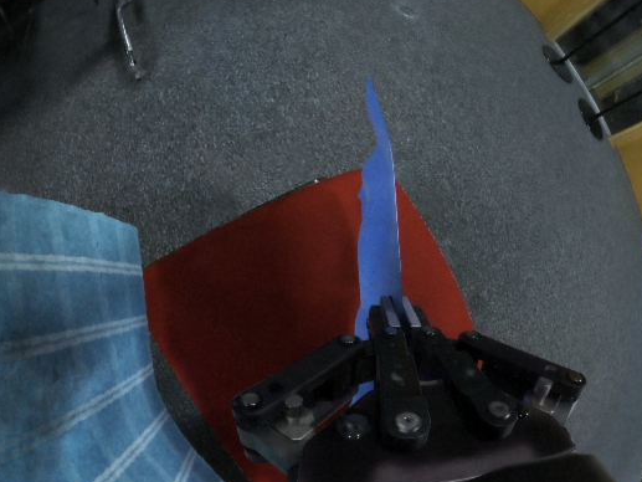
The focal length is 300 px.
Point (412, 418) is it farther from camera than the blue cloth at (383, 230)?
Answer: no
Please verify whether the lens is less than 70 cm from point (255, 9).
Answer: no
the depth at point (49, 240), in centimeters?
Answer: 16.0
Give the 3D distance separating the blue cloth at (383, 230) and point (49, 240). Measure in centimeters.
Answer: 26.5
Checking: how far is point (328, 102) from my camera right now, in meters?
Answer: 0.944
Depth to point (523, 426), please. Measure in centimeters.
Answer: 5.8
